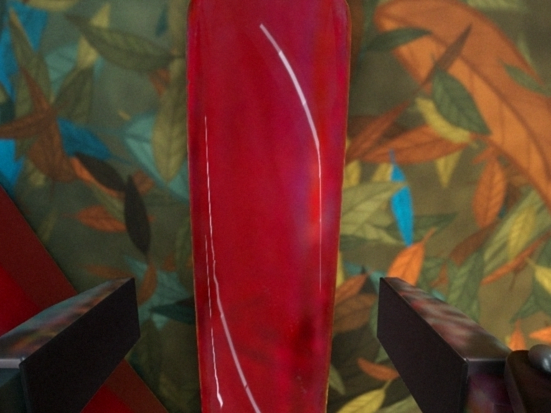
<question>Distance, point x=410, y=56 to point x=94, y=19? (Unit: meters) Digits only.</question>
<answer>0.115</answer>
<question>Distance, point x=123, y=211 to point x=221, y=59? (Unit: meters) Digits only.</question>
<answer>0.074</answer>
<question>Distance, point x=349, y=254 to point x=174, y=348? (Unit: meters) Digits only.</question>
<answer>0.092</answer>
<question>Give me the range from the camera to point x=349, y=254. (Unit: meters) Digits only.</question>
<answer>0.116</answer>
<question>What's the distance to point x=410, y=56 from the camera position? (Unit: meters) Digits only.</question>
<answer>0.102</answer>
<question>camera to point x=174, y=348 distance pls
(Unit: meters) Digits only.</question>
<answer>0.126</answer>
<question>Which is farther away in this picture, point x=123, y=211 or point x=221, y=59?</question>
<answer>point x=123, y=211</answer>
